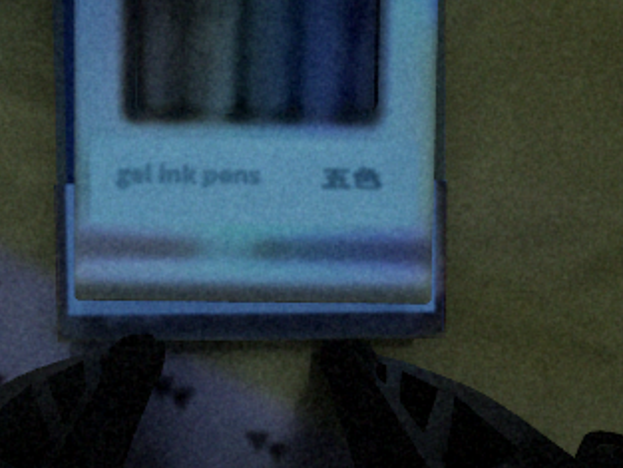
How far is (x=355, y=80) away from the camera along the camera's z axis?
107mm

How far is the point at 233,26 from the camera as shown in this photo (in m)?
0.103

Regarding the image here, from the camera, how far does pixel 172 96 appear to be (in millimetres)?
100

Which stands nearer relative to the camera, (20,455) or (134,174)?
(20,455)

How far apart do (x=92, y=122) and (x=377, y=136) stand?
61mm

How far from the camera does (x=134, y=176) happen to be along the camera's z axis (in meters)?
0.096

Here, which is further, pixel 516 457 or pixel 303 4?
pixel 303 4

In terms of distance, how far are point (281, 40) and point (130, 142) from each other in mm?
40

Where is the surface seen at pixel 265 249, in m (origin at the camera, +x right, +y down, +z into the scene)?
(-0.010, 0.003, 0.100)

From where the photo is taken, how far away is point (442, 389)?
84 millimetres

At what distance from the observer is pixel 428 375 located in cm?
9.2

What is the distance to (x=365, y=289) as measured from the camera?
0.104 meters

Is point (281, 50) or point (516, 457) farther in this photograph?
point (281, 50)

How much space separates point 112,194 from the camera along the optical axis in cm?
9.5

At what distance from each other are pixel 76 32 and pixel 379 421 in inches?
3.82

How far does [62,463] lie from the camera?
0.189 ft

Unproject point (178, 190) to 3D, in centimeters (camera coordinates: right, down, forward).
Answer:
(-2.9, -0.9, 9.7)

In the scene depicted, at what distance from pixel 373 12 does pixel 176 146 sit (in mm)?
52

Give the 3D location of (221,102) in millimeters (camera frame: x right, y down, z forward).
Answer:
(-20, -29, 102)

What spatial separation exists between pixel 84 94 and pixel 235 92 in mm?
32

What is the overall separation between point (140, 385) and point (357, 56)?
8.6cm
